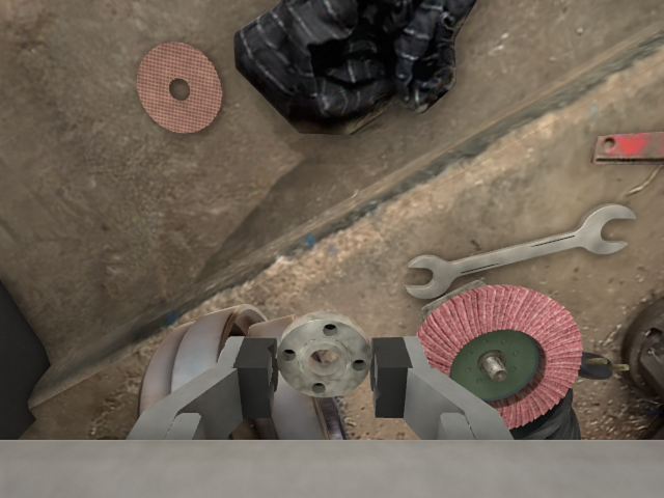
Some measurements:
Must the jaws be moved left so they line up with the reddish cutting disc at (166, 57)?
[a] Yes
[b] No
[a] Yes

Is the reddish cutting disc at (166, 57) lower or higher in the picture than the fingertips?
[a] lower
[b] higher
[b] higher

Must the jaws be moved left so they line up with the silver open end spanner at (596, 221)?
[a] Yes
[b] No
[b] No

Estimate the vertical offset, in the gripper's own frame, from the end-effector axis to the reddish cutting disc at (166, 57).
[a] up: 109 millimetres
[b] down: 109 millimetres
[a] up: 109 millimetres

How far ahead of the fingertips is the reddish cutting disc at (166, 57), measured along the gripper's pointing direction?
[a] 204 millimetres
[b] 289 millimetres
[a] 204 millimetres

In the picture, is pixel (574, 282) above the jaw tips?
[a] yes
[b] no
[a] yes

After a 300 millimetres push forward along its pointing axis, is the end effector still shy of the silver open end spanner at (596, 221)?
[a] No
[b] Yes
[a] No

